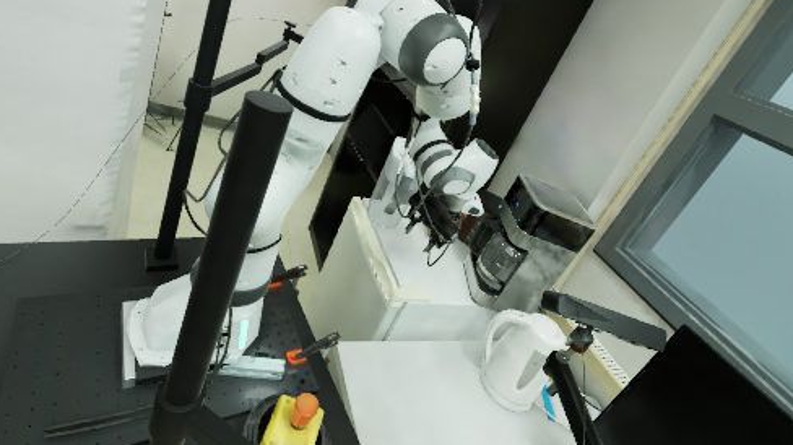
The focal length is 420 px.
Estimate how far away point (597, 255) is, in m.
1.340
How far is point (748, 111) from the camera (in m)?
1.039
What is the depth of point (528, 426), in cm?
107.8
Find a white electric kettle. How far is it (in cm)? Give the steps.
Pixel: (512, 382)
Edges: (494, 389), (542, 315)
Apparent span = sqrt((542 - 494)^2 + (389 - 315)^2) = 88 px
Actual span: about 23.2 cm
Distance from the camera = focal length * actual span / apparent span = 420 * 23.2 / 88 = 110.7 cm
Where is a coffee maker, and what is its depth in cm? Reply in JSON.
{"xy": [556, 224], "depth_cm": 109.2}
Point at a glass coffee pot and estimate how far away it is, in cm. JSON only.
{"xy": [501, 247], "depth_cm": 120.0}
